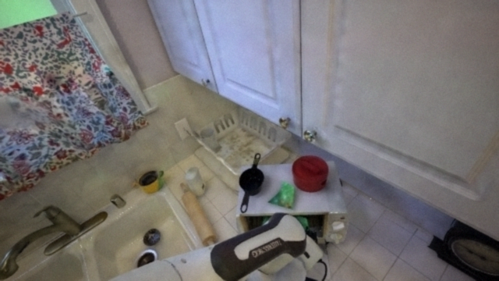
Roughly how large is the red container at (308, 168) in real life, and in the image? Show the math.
Physical span ~ 13.1 cm
Opposite edges: (310, 155), (310, 192)
Apparent span = 192 - 155 = 37 px
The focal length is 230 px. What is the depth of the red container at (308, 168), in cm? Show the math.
Distance from the camera = focal length * physical span / apparent span = 230 * 13.1 / 37 = 81.4 cm
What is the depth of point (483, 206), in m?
0.314
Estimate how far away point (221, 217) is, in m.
0.979
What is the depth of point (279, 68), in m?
0.490
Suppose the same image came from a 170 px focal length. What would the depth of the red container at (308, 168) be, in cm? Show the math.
Distance from the camera = focal length * physical span / apparent span = 170 * 13.1 / 37 = 60.2 cm
